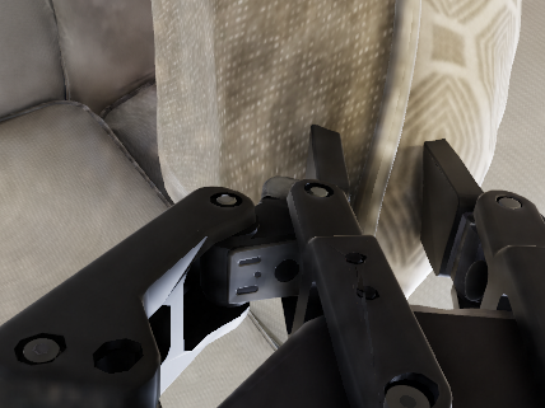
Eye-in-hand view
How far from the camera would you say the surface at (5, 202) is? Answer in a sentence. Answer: Seen from the camera, the surface at (5, 202) lies at a depth of 589 millimetres.
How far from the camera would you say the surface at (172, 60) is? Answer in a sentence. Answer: Seen from the camera, the surface at (172, 60) lies at a depth of 286 millimetres.
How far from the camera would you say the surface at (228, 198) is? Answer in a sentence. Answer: Seen from the camera, the surface at (228, 198) lies at a depth of 118 millimetres.
